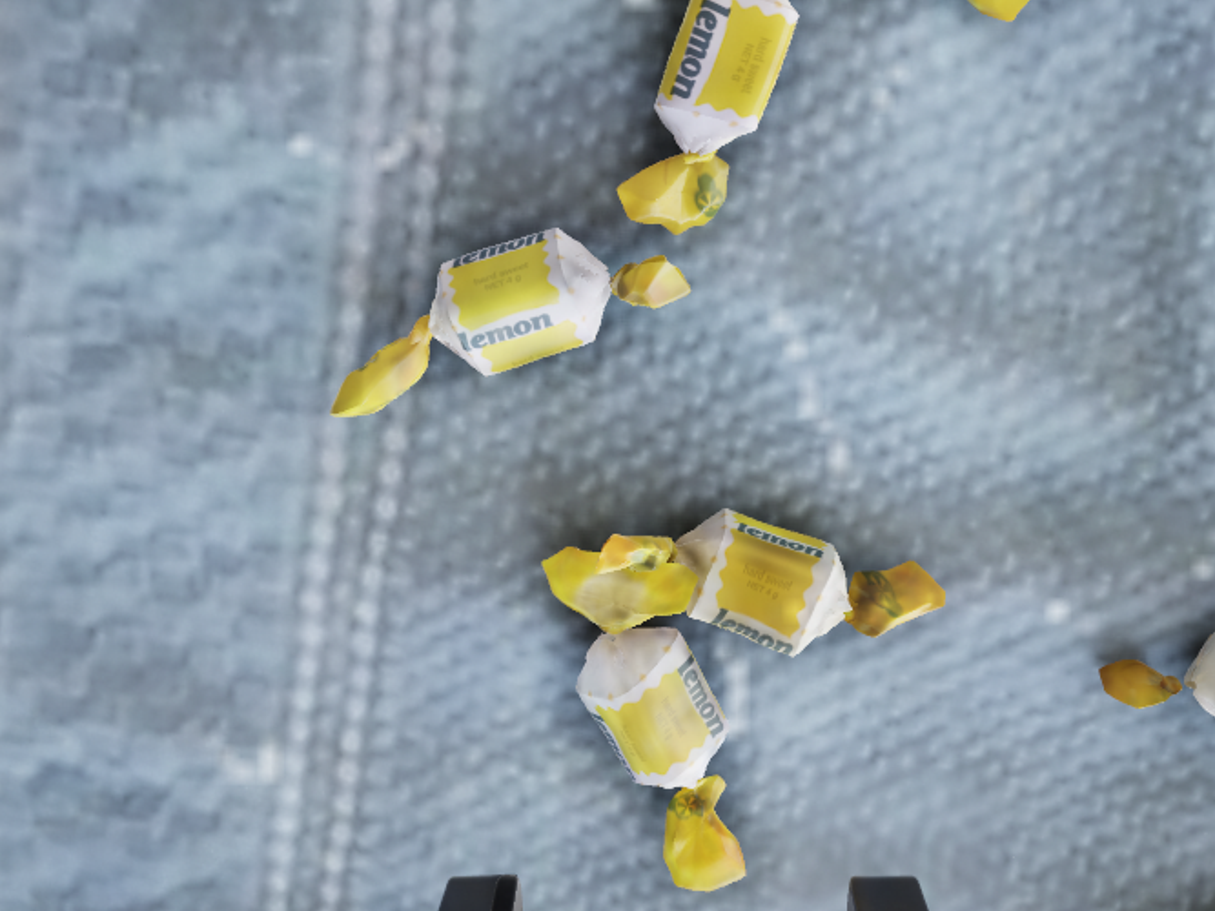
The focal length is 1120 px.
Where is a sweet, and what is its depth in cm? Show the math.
Location: (735, 70)
Edges: (683, 23), (786, 52)
Span in the image = √((786 − 683)² + (52 − 23)²) = 107 px
Actual span ≈ 1.4 cm
Depth = focal length × actual span / span in the image = 1120 × 1.4 / 107 = 14.7 cm
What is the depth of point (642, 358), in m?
0.165
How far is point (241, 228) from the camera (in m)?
0.161
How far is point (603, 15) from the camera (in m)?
0.156
